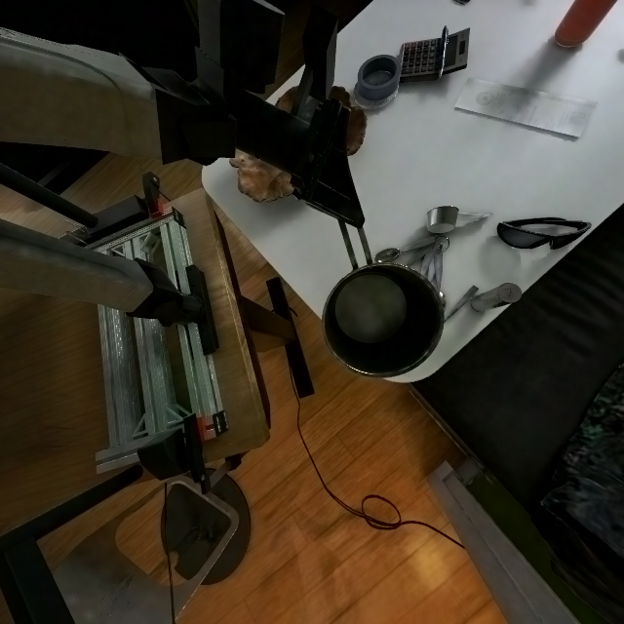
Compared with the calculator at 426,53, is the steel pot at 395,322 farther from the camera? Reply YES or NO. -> NO
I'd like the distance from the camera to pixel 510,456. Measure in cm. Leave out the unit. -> 54.5
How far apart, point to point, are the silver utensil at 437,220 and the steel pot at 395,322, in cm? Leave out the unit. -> 20.3
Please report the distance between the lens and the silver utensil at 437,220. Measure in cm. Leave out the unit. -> 41.4
